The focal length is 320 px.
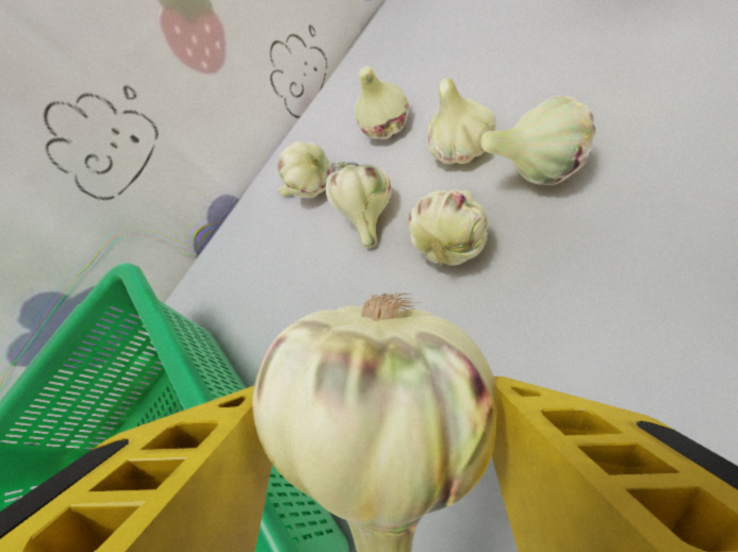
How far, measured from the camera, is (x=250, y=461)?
76mm

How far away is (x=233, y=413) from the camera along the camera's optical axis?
74 mm

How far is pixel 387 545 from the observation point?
0.269ft

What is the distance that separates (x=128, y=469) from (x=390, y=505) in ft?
0.163

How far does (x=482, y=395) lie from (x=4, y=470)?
19.36 inches

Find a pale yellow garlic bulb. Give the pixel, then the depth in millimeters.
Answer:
[373,385], 62 millimeters

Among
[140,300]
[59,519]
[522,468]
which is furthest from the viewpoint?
[140,300]

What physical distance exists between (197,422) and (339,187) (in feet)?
0.838

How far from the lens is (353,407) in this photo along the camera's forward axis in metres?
0.060

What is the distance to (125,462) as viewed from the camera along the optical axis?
0.058 metres

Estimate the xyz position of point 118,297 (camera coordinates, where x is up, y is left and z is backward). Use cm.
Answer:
(-2.1, 24.9, -32.0)

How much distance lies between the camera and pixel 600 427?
0.215 ft

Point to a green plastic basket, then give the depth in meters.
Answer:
(7, 469), 0.321 meters

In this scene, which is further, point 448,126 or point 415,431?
point 448,126

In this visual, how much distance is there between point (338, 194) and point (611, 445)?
276 millimetres

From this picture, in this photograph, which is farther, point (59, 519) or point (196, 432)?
point (196, 432)

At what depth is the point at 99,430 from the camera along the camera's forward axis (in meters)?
0.363

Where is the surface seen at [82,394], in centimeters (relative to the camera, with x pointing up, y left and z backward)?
(-12.5, 30.1, -33.7)

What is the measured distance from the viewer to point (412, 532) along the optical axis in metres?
0.084
